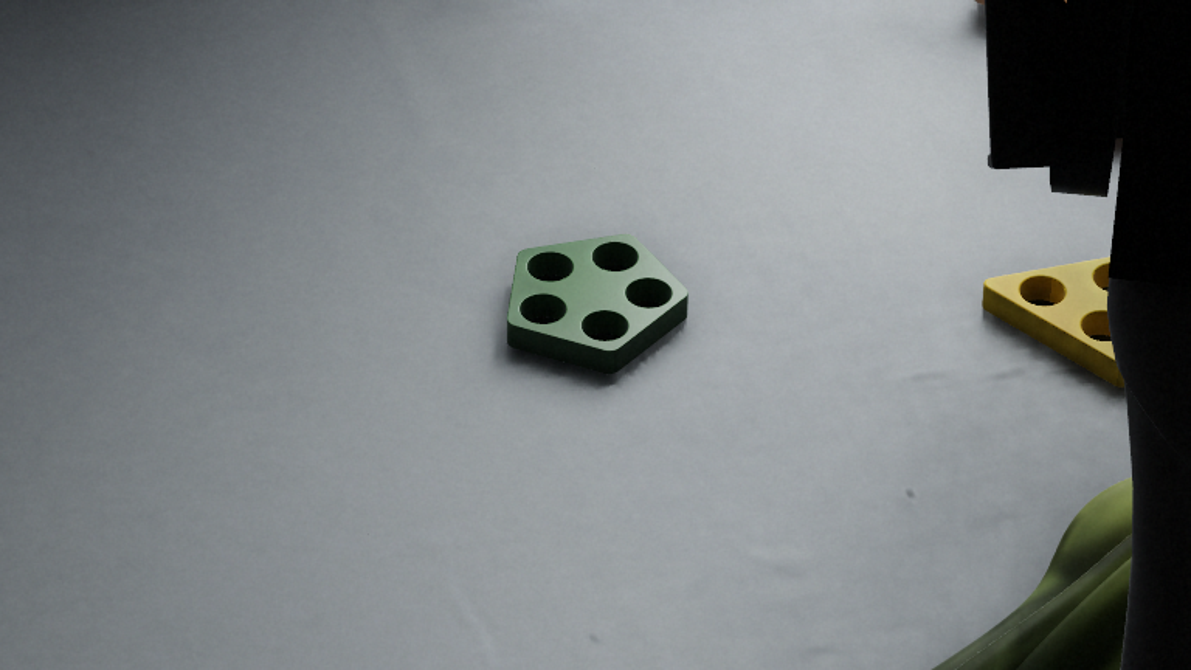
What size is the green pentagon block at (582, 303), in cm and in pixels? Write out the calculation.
True span: about 5.0 cm
Edge pixels: (508, 303), (688, 303)
Apparent span = 688 - 508 = 180 px
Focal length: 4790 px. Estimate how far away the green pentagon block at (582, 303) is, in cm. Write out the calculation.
Depth = focal length * true span / apparent span = 4790 * 5.0 / 180 = 133.1 cm
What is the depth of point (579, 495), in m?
1.27
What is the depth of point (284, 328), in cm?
132.5
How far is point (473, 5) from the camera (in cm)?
144.1
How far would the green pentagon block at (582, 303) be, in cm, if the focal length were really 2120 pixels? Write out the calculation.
Depth = focal length * true span / apparent span = 2120 * 5.0 / 180 = 58.9 cm
